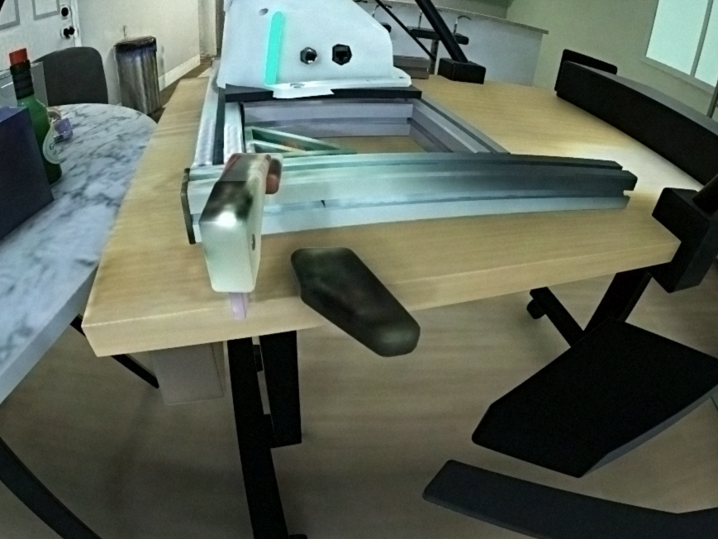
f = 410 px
[request] For this image, determine the depth of the long black slab @ column 676, row 120. I need it in cm. Just the number.
[reply] 52.4
[request] What depth does the camera see the point at column 455, row 419 at, in cm? Just the number.
[reply] 104.4
[request] What's the distance to the point at column 349, row 352 from the camera position, in cm? Just the number.
[reply] 120.6
[request] The long black slab @ column 676, row 120 is how far from the point at column 338, row 150, in cm? Just the number.
[reply] 63.7
